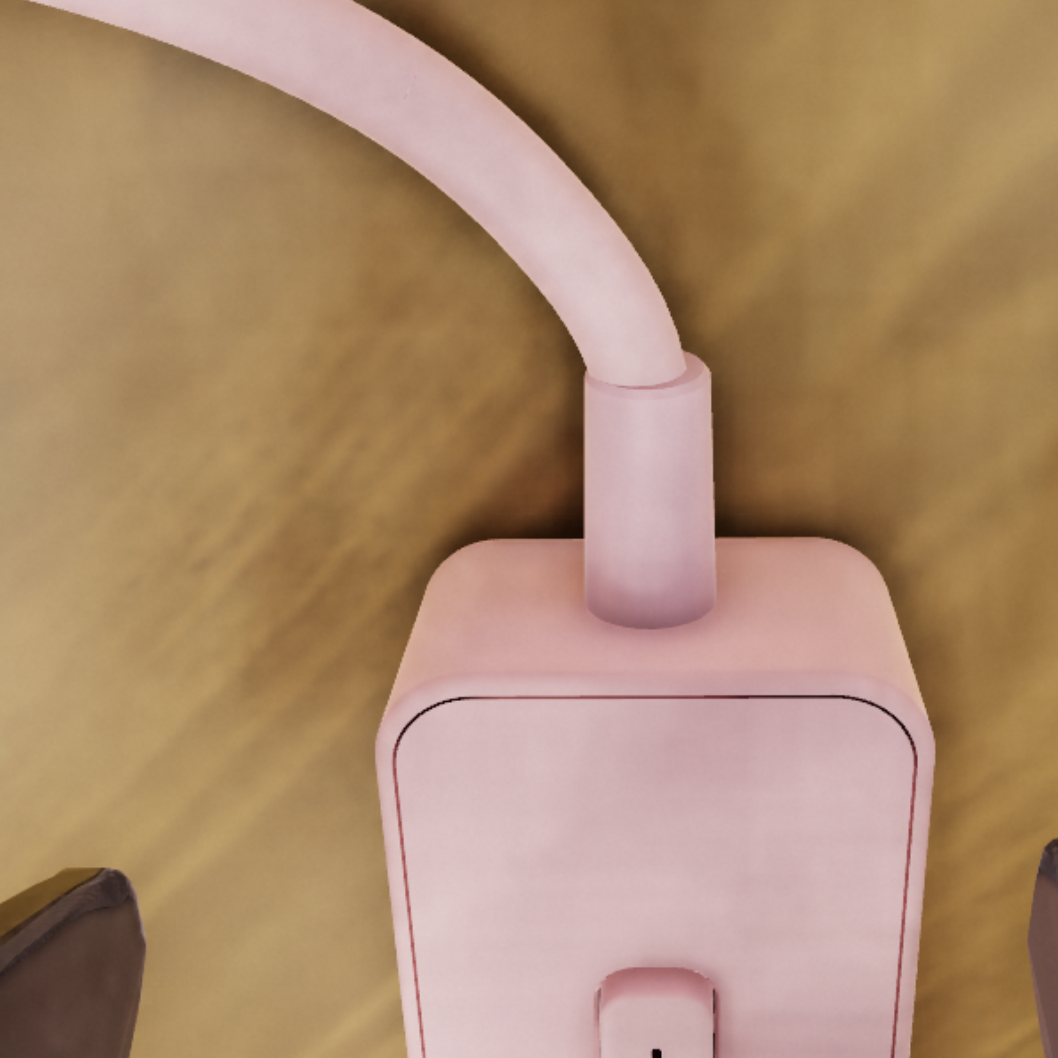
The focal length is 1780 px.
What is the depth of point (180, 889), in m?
0.183
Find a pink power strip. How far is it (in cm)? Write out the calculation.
Position in the image: (740, 978)
Edges: (380, 810), (933, 766)
Size in the image = sqrt((933 - 380)^2 + (810 - 766)^2) = 555 px
True size: about 4.4 cm
Depth = focal length * true size / size in the image = 1780 * 4.4 / 555 = 14.1 cm
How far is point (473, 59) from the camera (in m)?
0.140
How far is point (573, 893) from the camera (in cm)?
14.7
